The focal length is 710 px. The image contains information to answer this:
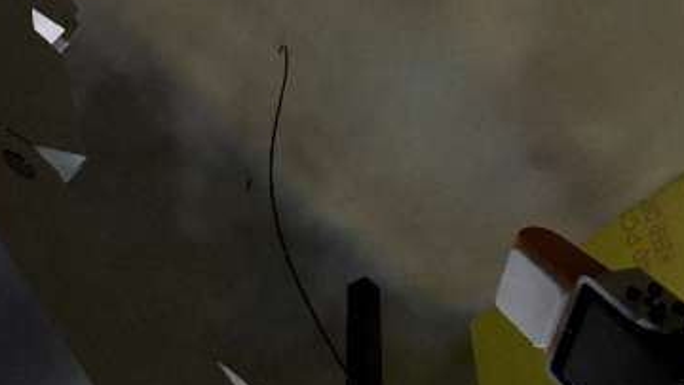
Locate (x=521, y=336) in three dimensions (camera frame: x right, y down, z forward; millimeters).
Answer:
(359, 289, 1391)

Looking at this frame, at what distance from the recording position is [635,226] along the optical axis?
1.27 metres

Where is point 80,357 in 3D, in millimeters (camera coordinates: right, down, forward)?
(-25, 16, 69)

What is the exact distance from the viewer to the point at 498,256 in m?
1.41

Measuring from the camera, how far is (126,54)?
1102 mm

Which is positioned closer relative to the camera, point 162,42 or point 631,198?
point 162,42

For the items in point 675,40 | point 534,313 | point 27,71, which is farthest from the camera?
point 675,40

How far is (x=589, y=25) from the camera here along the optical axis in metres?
1.05

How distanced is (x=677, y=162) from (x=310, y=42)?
68.1cm

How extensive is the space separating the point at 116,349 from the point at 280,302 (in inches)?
57.66

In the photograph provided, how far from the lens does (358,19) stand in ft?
3.46

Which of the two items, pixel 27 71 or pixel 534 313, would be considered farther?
pixel 534 313

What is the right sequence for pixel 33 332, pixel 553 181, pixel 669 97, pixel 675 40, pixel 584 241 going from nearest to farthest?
1. pixel 33 332
2. pixel 675 40
3. pixel 669 97
4. pixel 553 181
5. pixel 584 241

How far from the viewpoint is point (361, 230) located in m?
1.36

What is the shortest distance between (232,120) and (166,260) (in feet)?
1.29

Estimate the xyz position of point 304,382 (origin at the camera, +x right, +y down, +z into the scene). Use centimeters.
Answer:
(-9.1, 46.8, 173.5)

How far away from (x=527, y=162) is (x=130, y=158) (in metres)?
0.69

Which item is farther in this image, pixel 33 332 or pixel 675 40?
pixel 675 40

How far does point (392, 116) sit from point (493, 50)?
19.7 cm

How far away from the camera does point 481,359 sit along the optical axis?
1460 millimetres

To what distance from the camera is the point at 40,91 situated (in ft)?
0.37

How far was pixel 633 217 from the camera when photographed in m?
1.29

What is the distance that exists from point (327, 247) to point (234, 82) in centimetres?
41.1
